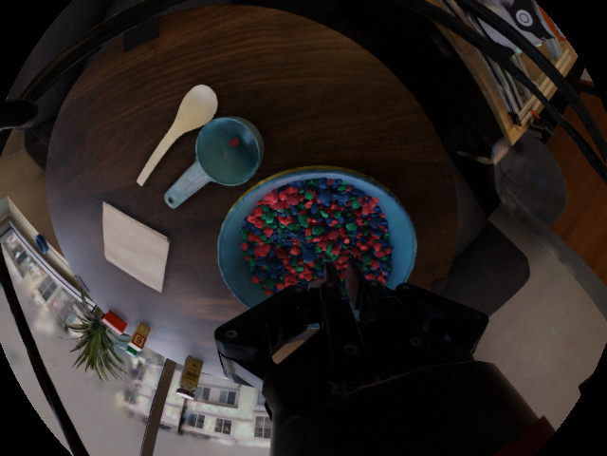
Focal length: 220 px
The straight-line distance between the gripper tips and the white spoon at pixel <200, 103> is 198 millimetres.
The horizontal offset in the image from the tool tip to the white napkin at pixel <149, 256> is 251 millimetres to the left.
The lateral offset of the blue measuring spoon at pixel <221, 171> from the gripper fingertips is 105 millimetres to the left.
Of the two candidates, pixel <75, 162> and the bowl at pixel <401, 250>, the one nearest the TCP is the bowl at pixel <401, 250>.
Relative to the end effector, pixel <172, 261> falls on the left.
Depth-wise, along the approach, the white napkin at pixel <149, 256> lies in front of the fingers by 98 millimetres.
Projected onto the approach axis, the distance from the fingertips to pixel <172, 261> comes to 105 millimetres.
The horizontal and vertical correction to target pixel <282, 161> is 48 millimetres to the left and 88 millimetres up.
